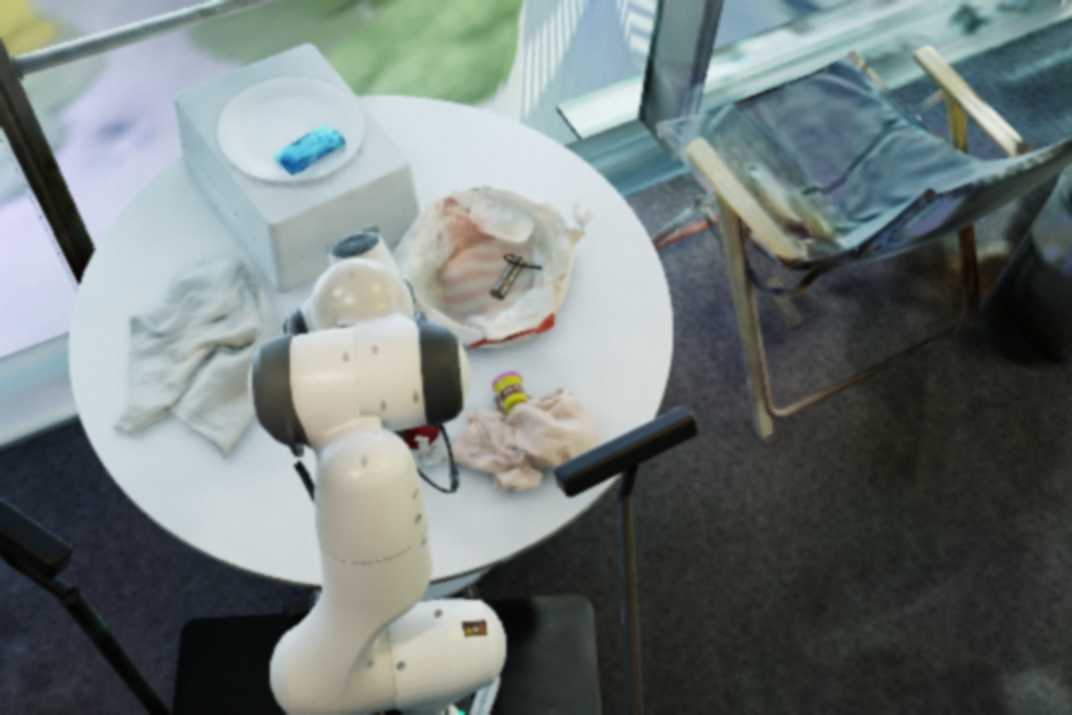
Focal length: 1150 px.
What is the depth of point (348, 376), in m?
1.11
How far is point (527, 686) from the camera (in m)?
1.69
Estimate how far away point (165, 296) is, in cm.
190.6
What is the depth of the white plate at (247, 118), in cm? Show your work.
True size ≈ 23.6 cm
Opposite edges: (218, 130), (363, 130)
Apparent size = 363 - 218 = 145 px
Depth = focal length × true size / apparent size = 1150 × 23.6 / 145 = 187.2 cm
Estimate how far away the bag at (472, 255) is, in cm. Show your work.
True size ≈ 29.0 cm
Opposite edges: (407, 233), (567, 289)
Apparent size = √((567 - 407)² + (289 - 233)²) = 170 px
Depth = focal length × true size / apparent size = 1150 × 29.0 / 170 = 196.2 cm
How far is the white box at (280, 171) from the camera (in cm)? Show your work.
True size ≈ 31.1 cm
Opposite edges: (222, 214), (367, 108)
Apparent size = √((367 - 222)² + (214 - 108)²) = 180 px
Depth = focal length × true size / apparent size = 1150 × 31.1 / 180 = 198.7 cm
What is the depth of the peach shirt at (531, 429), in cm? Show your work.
True size ≈ 19.8 cm
Opposite edges: (471, 468), (577, 400)
Apparent size = √((577 - 471)² + (468 - 400)²) = 126 px
Depth = focal length × true size / apparent size = 1150 × 19.8 / 126 = 180.7 cm
